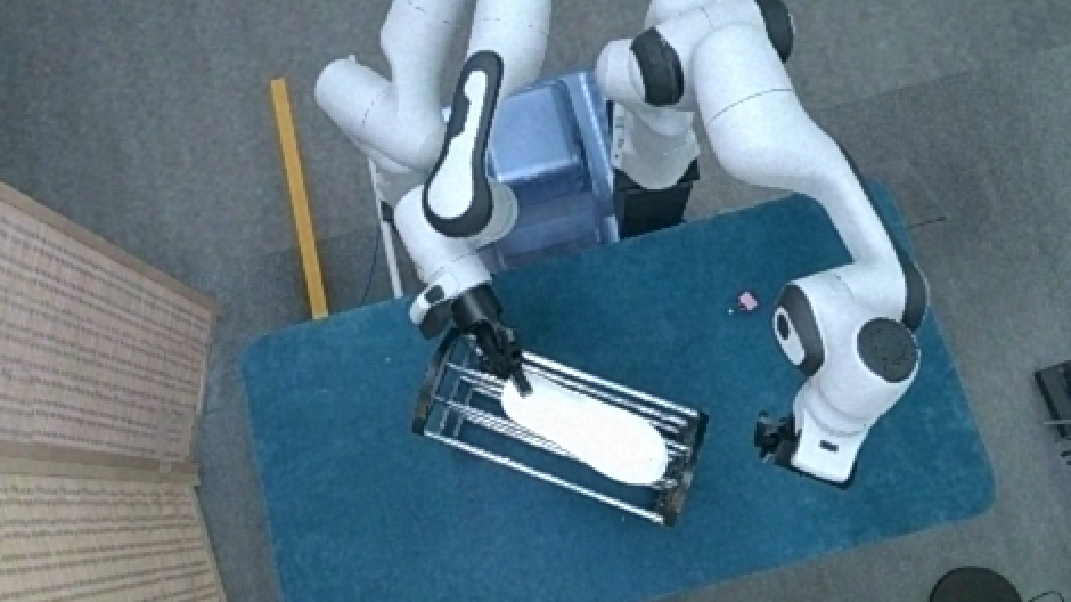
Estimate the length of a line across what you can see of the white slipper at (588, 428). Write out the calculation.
True size ≈ 27.4 cm
Opposite edges: (505, 387), (664, 467)
Size in the image = √((664 − 505)² + (467 − 387)²) = 178 px
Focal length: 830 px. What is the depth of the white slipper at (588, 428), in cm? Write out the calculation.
Distance = focal length × true size ÷ size in the image = 830 × 27.4 ÷ 178 = 127.8 cm
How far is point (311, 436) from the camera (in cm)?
167.9
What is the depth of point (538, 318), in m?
1.704
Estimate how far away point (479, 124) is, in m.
1.130
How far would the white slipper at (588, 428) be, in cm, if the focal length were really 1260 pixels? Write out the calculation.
Distance = focal length × true size ÷ size in the image = 1260 × 27.4 ÷ 178 = 194.0 cm
